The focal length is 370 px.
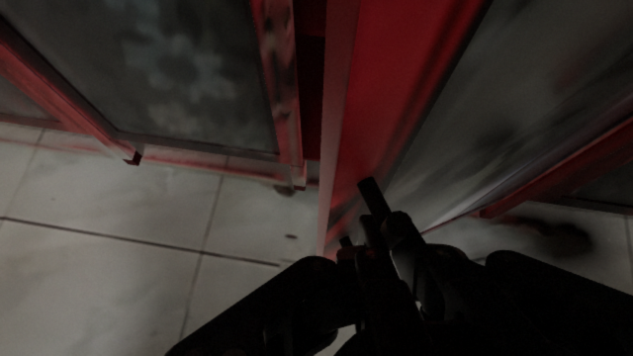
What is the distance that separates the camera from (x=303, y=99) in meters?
0.667

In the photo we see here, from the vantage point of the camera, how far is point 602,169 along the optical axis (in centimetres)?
47.7

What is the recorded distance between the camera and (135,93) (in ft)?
1.616

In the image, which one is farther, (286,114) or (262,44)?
(286,114)

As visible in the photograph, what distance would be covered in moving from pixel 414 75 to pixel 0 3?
455 mm

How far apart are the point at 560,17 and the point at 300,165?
1.730 feet

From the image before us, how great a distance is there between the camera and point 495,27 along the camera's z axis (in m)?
0.097

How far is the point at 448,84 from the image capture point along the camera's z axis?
0.117 metres

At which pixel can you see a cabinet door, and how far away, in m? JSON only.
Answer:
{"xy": [613, 193], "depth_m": 0.546}

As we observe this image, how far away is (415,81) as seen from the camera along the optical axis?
0.098 metres

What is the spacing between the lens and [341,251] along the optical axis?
138 millimetres

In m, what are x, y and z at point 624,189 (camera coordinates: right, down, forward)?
(0.437, 0.016, 0.529)

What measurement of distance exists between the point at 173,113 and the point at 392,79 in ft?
1.623

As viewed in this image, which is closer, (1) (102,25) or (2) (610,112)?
(2) (610,112)

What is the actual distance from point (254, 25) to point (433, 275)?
289mm

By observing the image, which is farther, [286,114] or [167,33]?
[286,114]

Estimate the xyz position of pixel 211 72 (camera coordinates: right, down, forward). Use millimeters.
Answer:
(-119, -119, 420)

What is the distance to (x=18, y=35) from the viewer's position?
40.5 centimetres
